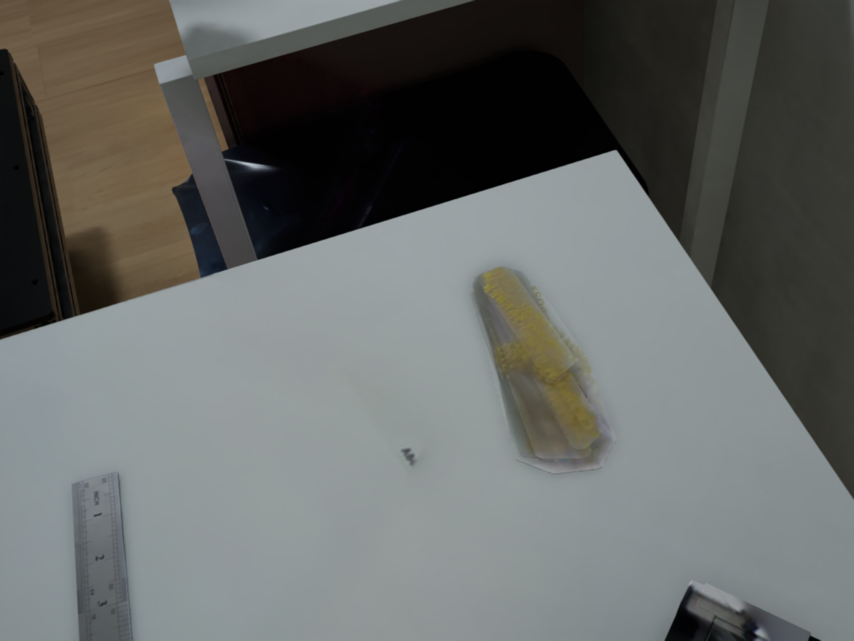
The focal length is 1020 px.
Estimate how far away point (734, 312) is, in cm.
136.0
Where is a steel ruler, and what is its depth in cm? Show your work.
Position in the image: (95, 559)
Endpoints: (75, 560), (125, 556)
Size in pixels = √((125 - 75)² + (560 - 556)²) = 50 px
True size ≈ 2.7 cm
Distance = focal length · true size / size in pixels = 1020 · 2.7 / 50 = 55.1 cm
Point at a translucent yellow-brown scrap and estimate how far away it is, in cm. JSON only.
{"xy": [524, 325], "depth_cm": 59.2}
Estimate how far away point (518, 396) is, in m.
0.57
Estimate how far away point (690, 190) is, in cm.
117.8
